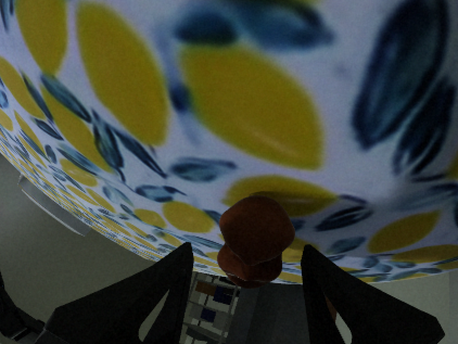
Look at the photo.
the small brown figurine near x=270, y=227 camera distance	3.1 inches
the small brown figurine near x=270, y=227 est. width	1.1 inches
